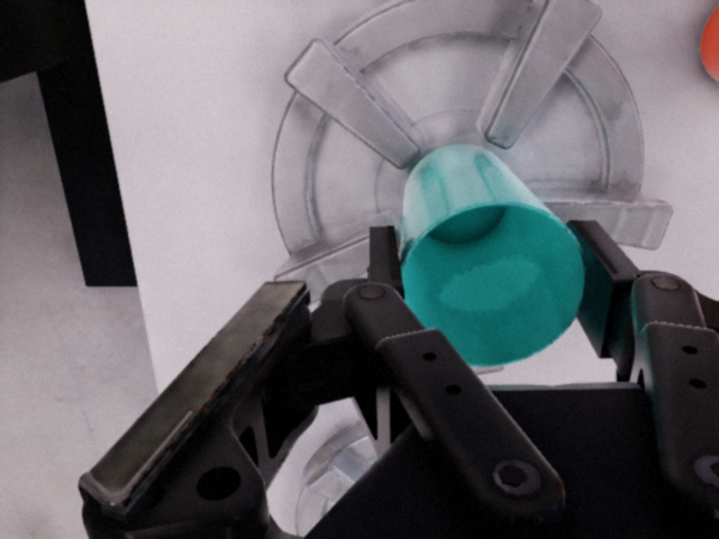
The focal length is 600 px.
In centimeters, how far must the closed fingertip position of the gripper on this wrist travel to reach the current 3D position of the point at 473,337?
2.5

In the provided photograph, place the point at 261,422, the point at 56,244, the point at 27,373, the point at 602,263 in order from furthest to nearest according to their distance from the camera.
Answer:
the point at 27,373
the point at 56,244
the point at 602,263
the point at 261,422

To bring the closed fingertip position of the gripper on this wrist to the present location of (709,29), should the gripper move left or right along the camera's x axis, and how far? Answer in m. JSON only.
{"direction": "right", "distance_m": 0.079}

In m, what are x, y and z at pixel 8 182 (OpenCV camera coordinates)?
(-0.407, -0.101, 0.699)

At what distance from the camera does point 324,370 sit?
12.3cm

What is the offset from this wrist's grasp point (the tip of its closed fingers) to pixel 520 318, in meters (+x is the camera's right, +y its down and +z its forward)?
(0.013, 0.020, 0.002)

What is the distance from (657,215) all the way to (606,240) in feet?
0.214

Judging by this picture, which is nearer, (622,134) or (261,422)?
(261,422)

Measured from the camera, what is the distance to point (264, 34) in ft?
0.657

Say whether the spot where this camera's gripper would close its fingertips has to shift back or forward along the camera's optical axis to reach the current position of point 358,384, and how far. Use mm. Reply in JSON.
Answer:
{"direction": "back", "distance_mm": 45}

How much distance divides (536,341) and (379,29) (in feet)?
0.349

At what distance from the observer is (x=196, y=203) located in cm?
22.8

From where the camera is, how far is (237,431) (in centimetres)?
9.8

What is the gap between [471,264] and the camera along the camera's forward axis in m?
0.206

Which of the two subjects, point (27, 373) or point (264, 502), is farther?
point (27, 373)

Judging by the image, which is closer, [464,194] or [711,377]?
[711,377]

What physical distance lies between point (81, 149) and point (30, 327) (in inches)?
11.72

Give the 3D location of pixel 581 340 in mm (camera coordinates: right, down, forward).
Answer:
(94, 30, 256)

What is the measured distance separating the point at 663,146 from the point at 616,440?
163 millimetres

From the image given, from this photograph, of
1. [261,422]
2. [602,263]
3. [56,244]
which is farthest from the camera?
[56,244]

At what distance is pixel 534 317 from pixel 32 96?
661 millimetres

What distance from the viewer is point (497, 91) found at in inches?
7.53

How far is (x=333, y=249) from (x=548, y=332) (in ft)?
0.264

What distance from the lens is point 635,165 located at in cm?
20.8

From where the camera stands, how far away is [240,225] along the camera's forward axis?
23.2 centimetres

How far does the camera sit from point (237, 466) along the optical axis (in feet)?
0.275

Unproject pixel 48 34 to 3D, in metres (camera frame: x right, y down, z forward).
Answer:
(-0.279, -0.211, 0.541)
